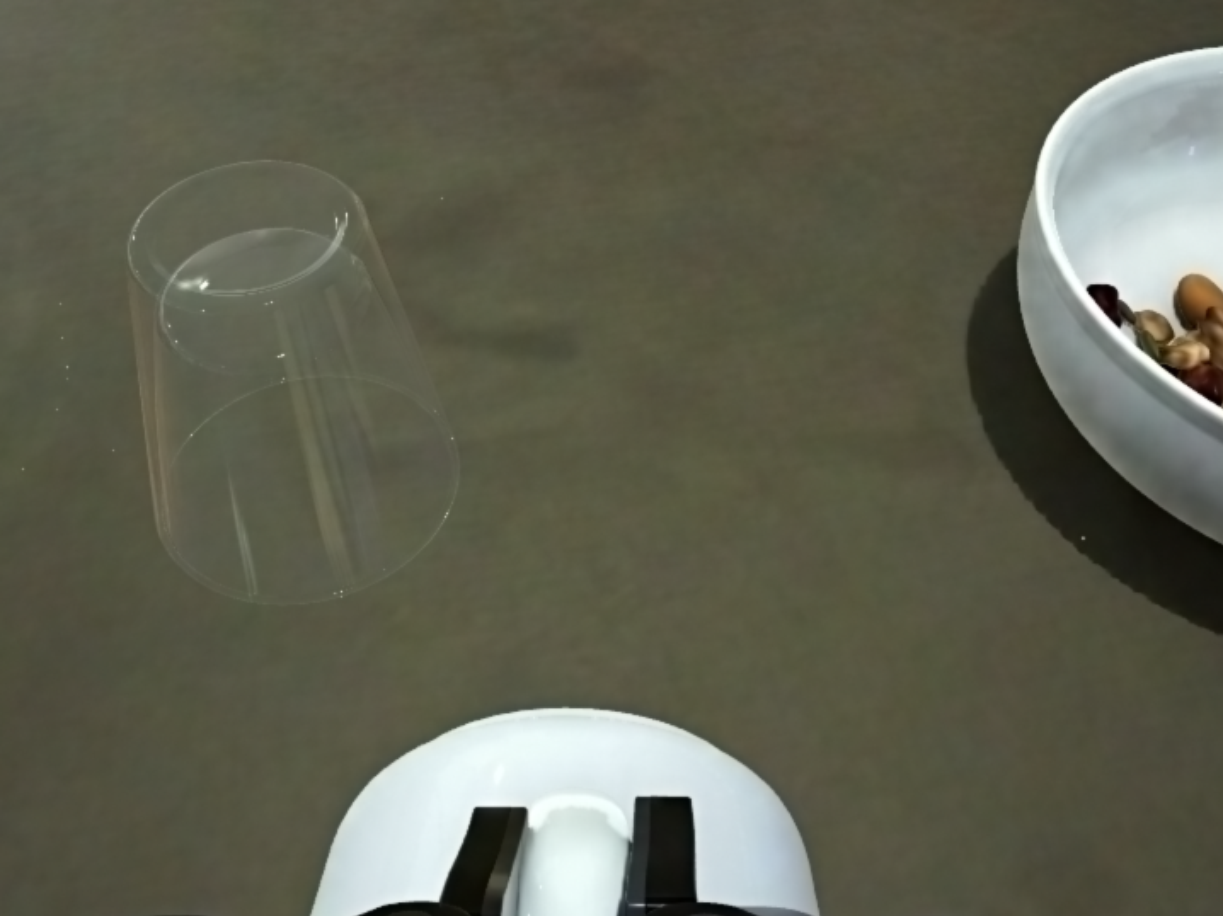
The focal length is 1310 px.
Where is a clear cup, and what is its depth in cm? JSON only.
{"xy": [309, 372], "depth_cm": 27.1}
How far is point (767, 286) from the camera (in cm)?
39.0
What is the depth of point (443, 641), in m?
0.302
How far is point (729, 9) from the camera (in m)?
0.500
